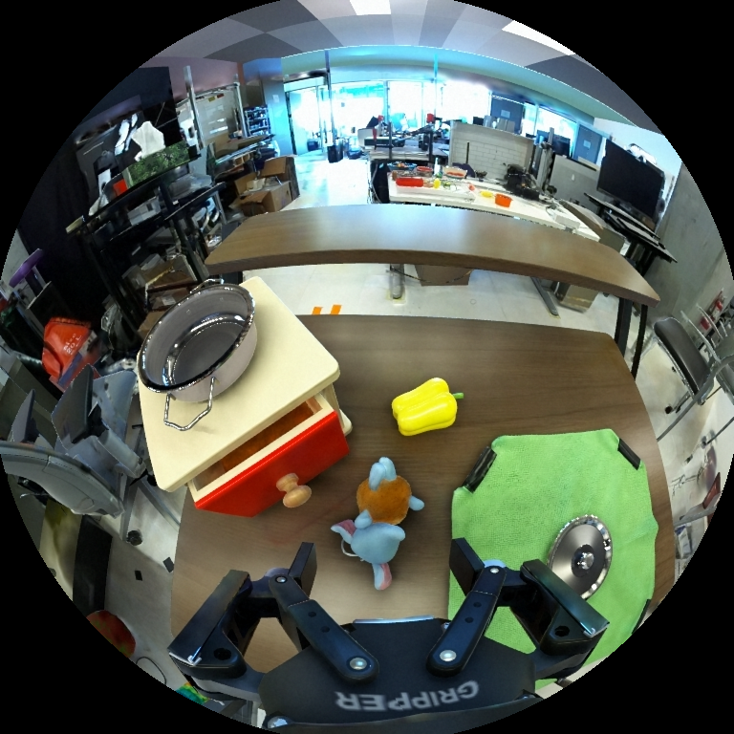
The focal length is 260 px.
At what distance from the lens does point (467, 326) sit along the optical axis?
336 millimetres

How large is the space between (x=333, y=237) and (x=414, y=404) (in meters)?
0.183

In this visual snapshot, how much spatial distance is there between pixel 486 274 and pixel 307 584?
191.7 cm

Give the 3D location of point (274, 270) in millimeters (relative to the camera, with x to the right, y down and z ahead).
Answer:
(-665, -693, 1707)

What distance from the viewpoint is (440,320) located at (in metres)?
0.344

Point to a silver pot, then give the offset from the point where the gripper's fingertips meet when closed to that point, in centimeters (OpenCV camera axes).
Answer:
(179,357), offset (-16.4, -12.2, 3.8)

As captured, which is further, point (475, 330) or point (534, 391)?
point (475, 330)

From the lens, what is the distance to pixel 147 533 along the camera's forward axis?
26.34 inches

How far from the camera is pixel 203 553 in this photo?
0.173 m

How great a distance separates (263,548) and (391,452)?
155mm

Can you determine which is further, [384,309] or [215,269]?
[384,309]

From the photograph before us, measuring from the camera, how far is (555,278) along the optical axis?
0.216m

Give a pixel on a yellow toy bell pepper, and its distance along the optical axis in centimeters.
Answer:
[431,397], 22.7 centimeters

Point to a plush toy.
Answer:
[375,516]

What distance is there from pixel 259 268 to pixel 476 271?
1751 millimetres

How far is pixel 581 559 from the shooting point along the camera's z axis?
0.456 ft

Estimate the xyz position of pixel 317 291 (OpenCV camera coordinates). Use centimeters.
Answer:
(-30.1, -46.5, 152.5)

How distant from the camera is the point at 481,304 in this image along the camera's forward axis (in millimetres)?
1423

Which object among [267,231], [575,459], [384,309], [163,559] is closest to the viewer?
[575,459]

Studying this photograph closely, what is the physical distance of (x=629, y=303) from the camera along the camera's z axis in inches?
11.10
